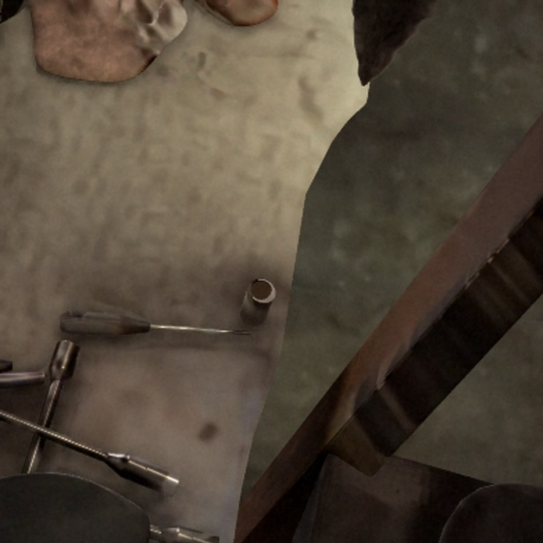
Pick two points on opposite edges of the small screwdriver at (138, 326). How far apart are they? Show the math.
True size ≈ 12.3 cm
Endpoints: (60, 321), (251, 334)
Apparent size = √((251 − 60)² + (334 − 321)²) = 191 px
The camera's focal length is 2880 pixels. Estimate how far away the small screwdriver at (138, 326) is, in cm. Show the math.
Distance from the camera = focal length × true size / apparent size = 2880 × 12.3 / 191 = 185.5 cm
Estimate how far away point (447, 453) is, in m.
2.222
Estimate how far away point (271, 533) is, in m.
2.058
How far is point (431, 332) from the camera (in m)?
1.762
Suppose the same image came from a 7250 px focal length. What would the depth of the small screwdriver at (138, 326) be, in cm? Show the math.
Distance from the camera = focal length × true size / apparent size = 7250 × 12.3 / 191 = 466.9 cm
